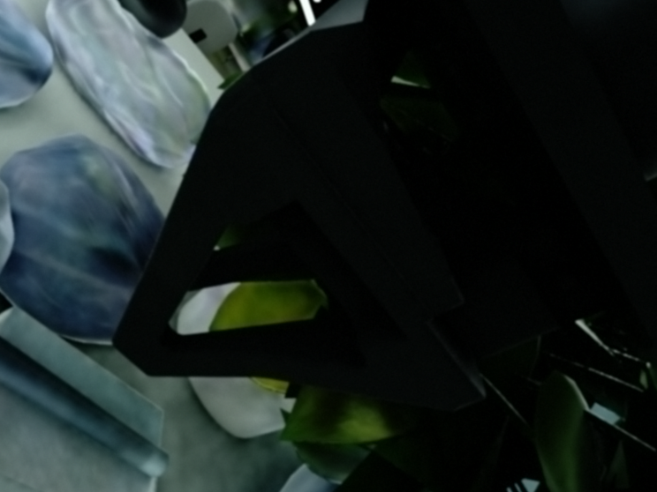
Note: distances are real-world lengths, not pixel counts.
From the point at x=153, y=48 to the point at x=524, y=314 it is 18.9 inches.
Along the viewing axis, the point at x=174, y=190 lies beyond the point at x=245, y=283 by 8.6 inches.
From where the picture was taken, the point at x=190, y=151 is about 16.3 inches away.
Measured in 3D, the distance from the point at x=245, y=283 to the point at x=190, y=151 is 10.8 inches.
The point at x=133, y=121 sits 13.5 inches from the camera.
Along the camera's viewing axis, the point at x=472, y=415 is 5.7 inches out.
Measured from the camera, the point at x=524, y=314 is 2.8 inches away.
